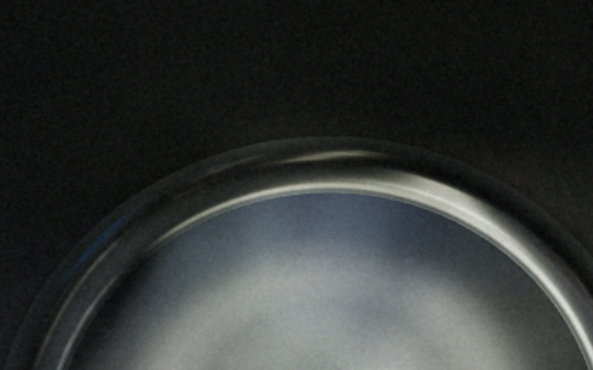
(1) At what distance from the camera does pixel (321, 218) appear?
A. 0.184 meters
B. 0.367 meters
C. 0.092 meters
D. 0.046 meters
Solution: A.
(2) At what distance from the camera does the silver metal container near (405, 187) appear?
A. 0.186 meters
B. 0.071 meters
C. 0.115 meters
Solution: A.
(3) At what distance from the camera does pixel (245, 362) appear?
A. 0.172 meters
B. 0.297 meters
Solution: A.
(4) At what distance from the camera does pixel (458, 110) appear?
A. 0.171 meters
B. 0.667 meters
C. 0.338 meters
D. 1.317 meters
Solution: A.
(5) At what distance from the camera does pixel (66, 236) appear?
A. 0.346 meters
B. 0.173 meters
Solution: B.
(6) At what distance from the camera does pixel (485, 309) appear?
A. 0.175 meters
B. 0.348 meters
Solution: A.
